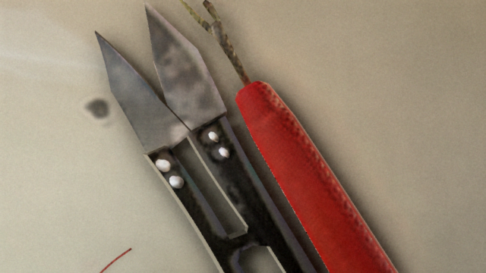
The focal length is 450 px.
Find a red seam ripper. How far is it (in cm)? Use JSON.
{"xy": [338, 215], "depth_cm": 10.7}
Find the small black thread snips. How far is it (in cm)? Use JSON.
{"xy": [230, 170], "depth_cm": 11.2}
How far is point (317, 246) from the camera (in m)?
0.108
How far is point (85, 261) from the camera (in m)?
0.118
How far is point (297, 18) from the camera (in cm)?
11.9
